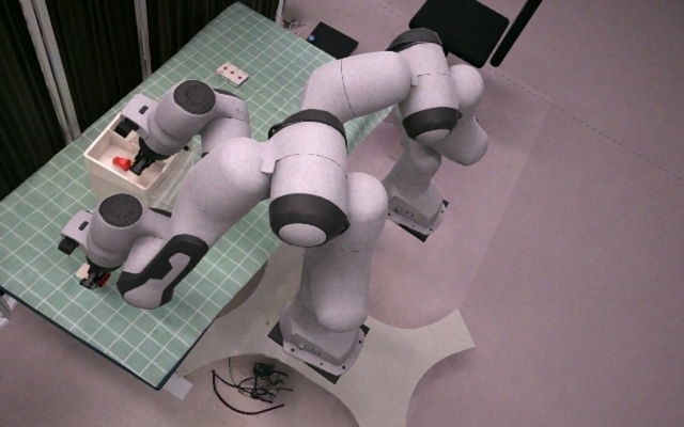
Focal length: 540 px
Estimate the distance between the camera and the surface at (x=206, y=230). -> 2.8 ft from the camera.
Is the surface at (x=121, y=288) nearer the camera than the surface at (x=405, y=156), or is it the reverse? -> Should be the surface at (x=121, y=288).
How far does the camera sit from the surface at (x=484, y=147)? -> It's roughly 4.3 ft from the lens.
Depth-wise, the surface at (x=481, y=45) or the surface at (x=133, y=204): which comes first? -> Looks like the surface at (x=133, y=204).
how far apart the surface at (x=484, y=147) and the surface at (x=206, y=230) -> It's about 2.5 ft.
